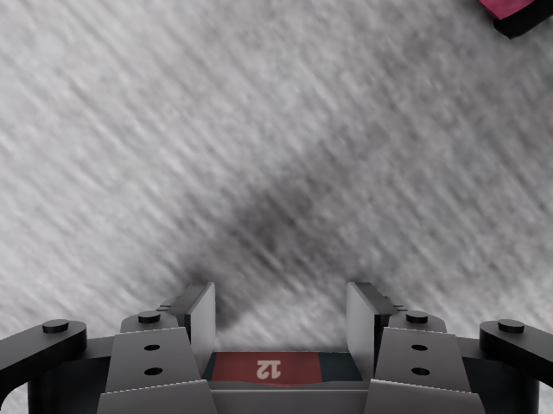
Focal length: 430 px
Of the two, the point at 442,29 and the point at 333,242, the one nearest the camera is the point at 442,29.
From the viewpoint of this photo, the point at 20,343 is 83 millimetres away.
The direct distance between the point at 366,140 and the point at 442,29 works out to 36 millimetres.
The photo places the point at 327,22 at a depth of 118 millimetres.
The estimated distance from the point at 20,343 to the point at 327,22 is 106 millimetres.
